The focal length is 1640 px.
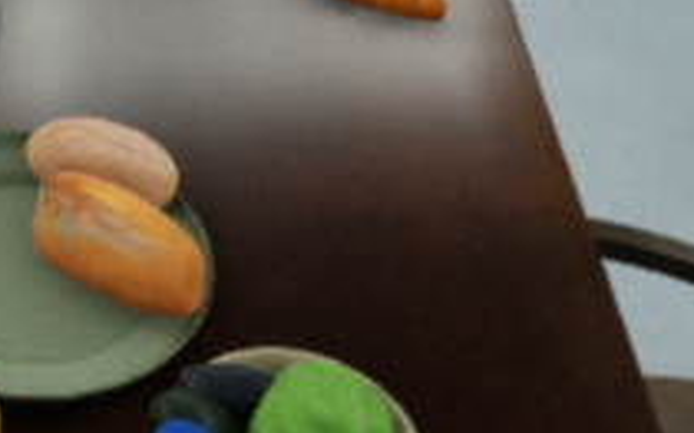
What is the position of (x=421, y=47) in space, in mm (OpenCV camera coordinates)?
(66, -150, 1472)

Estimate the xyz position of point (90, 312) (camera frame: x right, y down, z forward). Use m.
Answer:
(-0.181, 0.068, 1.157)

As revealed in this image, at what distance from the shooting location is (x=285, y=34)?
1446 mm

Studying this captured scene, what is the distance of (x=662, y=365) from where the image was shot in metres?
2.334

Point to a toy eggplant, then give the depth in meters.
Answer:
(223, 378), 1.038 meters

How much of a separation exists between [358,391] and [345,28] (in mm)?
513

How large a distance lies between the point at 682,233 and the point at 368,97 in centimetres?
124.7

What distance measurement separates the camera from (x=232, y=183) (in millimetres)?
1292

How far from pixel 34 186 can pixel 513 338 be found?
375 millimetres

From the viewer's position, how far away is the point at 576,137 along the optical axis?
104.97 inches

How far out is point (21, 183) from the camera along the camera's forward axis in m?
1.234

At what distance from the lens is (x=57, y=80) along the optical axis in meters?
1.338

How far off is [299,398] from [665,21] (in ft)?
6.833

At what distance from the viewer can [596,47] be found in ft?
9.377

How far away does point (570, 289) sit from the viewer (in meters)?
1.284
